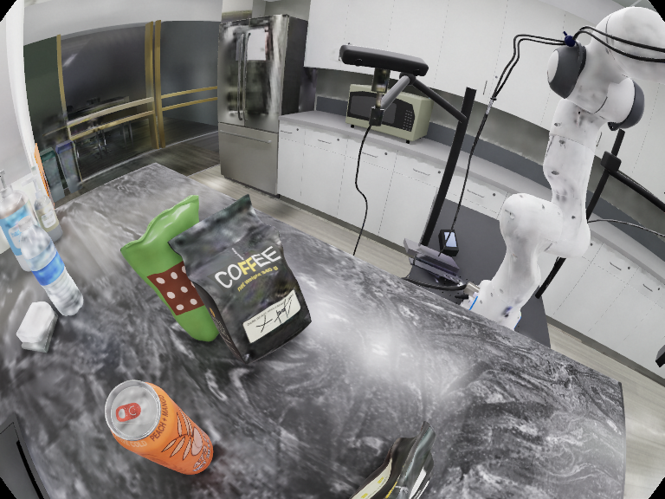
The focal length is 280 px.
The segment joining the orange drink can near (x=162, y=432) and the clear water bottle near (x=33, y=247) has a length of 38cm.
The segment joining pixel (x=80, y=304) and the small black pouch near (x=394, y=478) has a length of 57cm.
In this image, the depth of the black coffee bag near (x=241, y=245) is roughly 36cm.
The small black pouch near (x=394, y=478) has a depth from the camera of 19cm.
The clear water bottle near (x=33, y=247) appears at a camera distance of 25cm.
